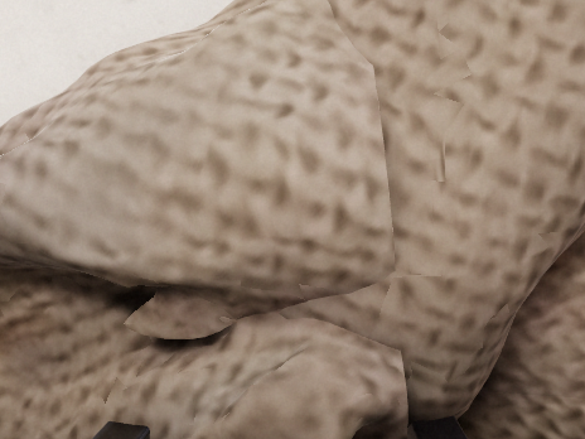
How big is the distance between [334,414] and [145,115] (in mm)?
46

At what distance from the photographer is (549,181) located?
0.100 meters

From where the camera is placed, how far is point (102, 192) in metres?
0.107

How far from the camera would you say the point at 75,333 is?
12.4 cm

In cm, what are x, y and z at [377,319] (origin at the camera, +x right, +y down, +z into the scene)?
(1.1, 1.3, 10.6)

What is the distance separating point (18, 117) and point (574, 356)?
93 millimetres

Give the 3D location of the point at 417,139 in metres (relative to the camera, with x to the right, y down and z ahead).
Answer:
(0.016, -0.010, 0.103)

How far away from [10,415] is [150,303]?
0.112ft

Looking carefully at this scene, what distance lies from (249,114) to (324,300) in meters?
0.027

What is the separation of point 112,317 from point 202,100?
38 mm

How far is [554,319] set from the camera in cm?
12.4

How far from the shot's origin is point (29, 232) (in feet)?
0.352

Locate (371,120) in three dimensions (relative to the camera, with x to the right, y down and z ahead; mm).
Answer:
(10, -13, 104)

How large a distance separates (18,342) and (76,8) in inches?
3.27

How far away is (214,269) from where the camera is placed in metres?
0.105

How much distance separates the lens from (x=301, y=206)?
4.03 inches

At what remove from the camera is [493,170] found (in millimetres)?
100

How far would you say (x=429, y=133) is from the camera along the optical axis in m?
0.103
